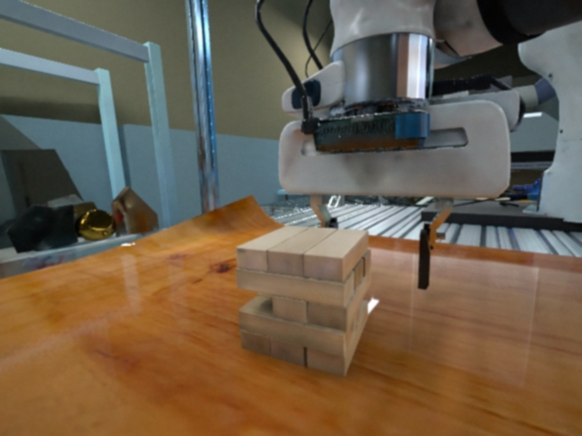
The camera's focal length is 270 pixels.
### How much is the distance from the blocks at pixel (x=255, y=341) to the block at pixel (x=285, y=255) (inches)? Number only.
2.7

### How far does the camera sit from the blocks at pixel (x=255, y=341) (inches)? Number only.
7.4

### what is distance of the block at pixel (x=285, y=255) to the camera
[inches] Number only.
6.6

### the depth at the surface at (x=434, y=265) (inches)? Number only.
13.5

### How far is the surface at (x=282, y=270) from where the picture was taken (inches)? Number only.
6.7

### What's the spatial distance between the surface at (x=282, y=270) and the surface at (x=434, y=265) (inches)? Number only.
10.0

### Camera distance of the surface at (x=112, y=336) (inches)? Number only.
8.5

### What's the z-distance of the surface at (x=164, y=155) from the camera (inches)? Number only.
46.6

